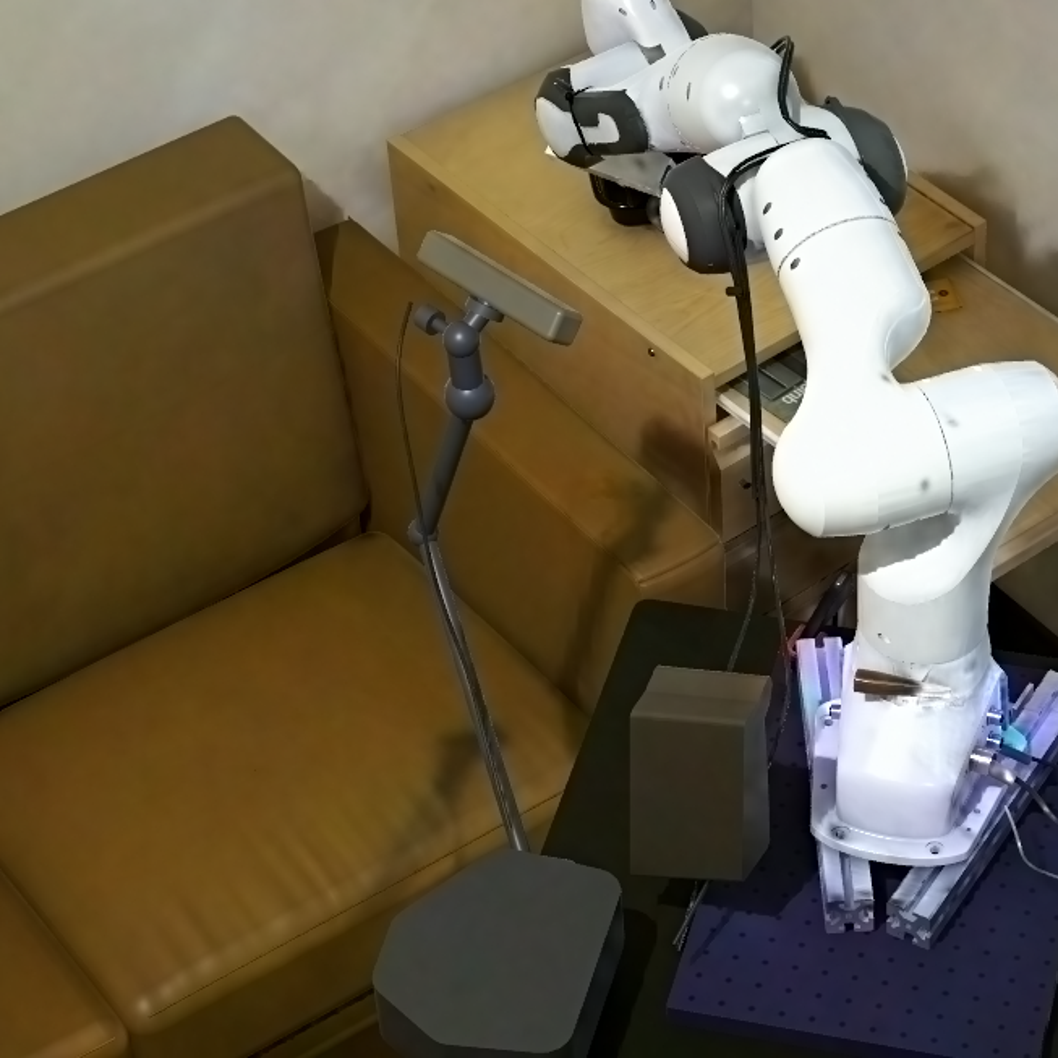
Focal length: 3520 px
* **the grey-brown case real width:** 0.11 m.
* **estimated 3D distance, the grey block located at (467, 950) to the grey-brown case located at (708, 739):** 0.27 m.
